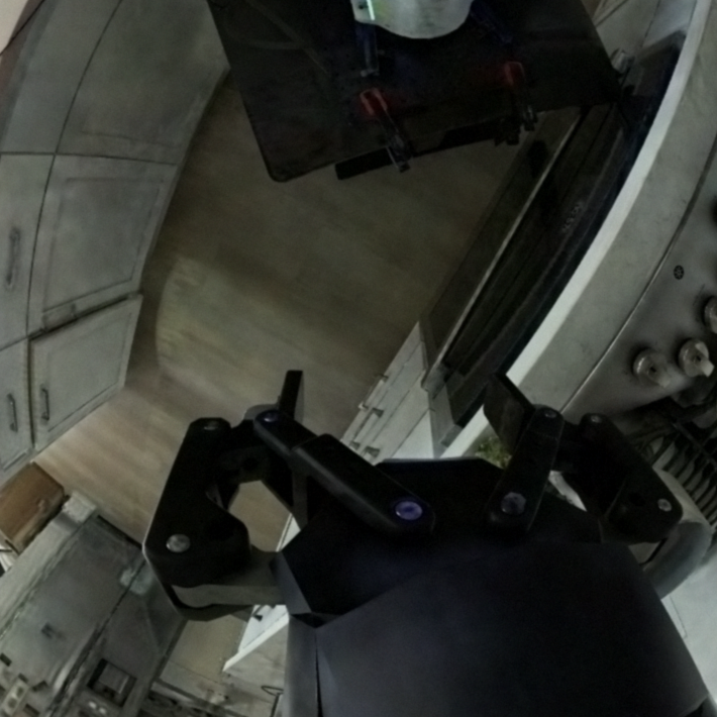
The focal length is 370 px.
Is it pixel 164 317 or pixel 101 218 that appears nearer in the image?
pixel 101 218

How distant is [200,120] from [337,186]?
1.976ft

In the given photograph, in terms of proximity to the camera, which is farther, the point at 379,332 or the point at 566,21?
the point at 379,332

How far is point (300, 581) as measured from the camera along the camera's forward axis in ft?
0.207

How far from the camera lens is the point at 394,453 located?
2.367 ft

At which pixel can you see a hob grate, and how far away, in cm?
(704,438), 32.6 cm

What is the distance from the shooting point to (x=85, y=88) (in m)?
0.513

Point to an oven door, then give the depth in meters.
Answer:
[496,267], 0.553 meters

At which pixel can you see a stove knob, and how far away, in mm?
(647, 373), 305 mm

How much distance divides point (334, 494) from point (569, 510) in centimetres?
6.2

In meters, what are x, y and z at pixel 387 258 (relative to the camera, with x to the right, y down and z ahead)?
(0.102, -0.350, 1.256)

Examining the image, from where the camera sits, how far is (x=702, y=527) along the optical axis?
262 millimetres

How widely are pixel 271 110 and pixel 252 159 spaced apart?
0.813 meters

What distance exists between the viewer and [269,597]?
2.72 inches

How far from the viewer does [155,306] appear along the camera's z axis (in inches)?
56.28

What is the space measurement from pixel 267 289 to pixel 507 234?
3.291 feet

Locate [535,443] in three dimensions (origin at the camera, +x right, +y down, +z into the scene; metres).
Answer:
(0.052, 0.025, 0.098)

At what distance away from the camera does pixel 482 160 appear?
1.085m

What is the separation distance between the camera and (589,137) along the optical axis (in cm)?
46.2

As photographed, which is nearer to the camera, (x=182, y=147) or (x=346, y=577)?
(x=346, y=577)
